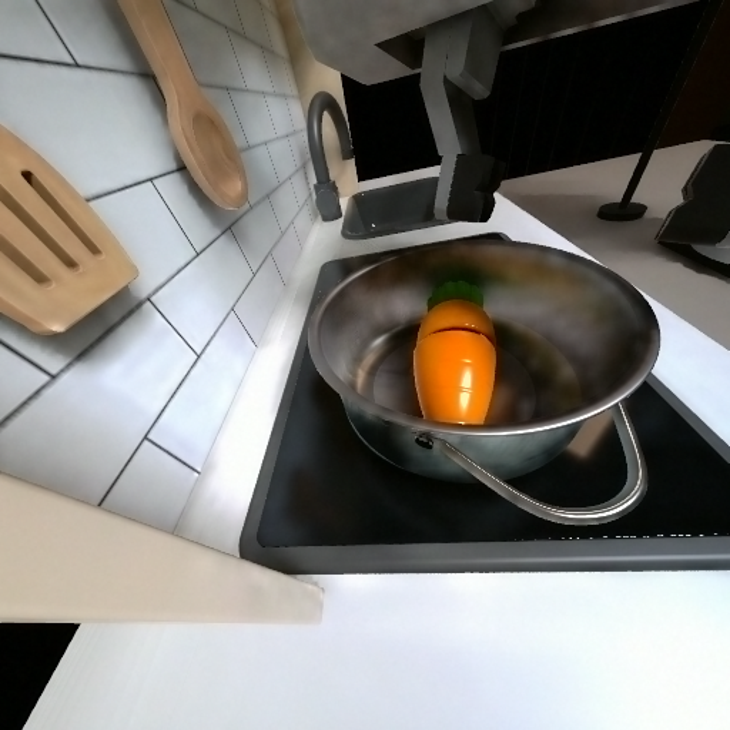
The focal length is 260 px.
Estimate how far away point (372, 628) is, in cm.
8.3
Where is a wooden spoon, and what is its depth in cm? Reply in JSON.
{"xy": [227, 176], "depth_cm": 15.7}
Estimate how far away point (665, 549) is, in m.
0.082
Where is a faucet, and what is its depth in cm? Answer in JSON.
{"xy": [322, 100], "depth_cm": 34.8}
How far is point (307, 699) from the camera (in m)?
0.075
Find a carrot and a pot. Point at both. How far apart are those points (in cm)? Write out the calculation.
Carrot: pixel (444, 384), depth ≈ 10.2 cm
Pot: pixel (538, 318), depth ≈ 13.8 cm
Difference across the image ≈ 6.8 cm
Depth difference = 13.8 - 10.2 = 3.6 cm
Total distance = sqrt(difference across the image^2 + depth difference^2) = sqrt(6.8^2 + 3.6^2) = 7.7 cm
